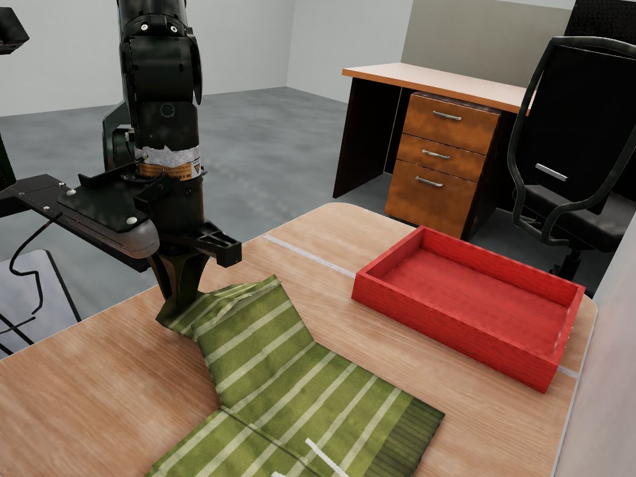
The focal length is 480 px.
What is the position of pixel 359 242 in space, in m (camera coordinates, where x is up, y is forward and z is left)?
(-0.007, 0.752, -0.065)

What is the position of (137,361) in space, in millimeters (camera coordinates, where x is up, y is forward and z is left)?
(-120, 461, 177)

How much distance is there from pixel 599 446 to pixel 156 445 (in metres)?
0.318

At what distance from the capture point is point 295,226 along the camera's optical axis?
2.534 feet

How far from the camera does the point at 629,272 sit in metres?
0.529

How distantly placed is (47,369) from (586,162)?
1642 millimetres

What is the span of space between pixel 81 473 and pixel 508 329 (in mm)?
480

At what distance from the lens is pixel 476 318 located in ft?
1.981

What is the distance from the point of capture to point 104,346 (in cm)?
47.2

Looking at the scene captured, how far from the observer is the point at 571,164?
163.0 cm

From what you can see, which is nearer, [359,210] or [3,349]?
[359,210]

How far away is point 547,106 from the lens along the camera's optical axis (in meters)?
1.710

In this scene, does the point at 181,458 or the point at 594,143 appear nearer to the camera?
the point at 181,458

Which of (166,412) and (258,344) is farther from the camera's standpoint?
(258,344)

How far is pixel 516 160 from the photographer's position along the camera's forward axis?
1853mm

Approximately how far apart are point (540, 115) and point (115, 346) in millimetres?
1706

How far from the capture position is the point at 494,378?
51.6 cm
